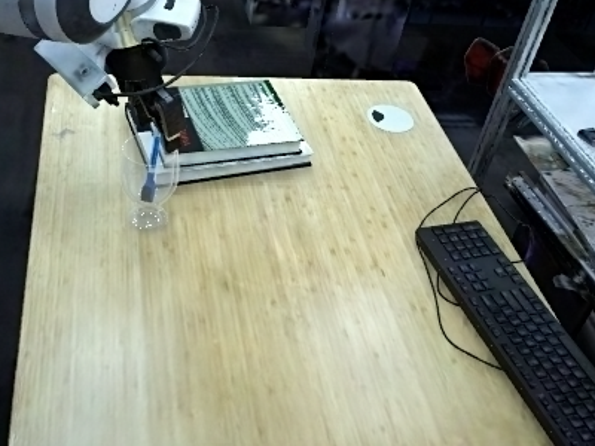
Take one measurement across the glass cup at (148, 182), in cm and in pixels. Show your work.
Real size ≈ 15.1 cm
Endpoints: (148, 132), (148, 231)
Apparent size = 231 - 132 = 99 px
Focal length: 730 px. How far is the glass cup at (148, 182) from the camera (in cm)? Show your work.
Depth = focal length * real size / apparent size = 730 * 15.1 / 99 = 111.3 cm
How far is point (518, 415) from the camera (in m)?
0.939
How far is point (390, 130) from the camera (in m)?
1.416
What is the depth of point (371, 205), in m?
1.230
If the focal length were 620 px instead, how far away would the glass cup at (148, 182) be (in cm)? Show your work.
Depth = focal length * real size / apparent size = 620 * 15.1 / 99 = 94.6 cm
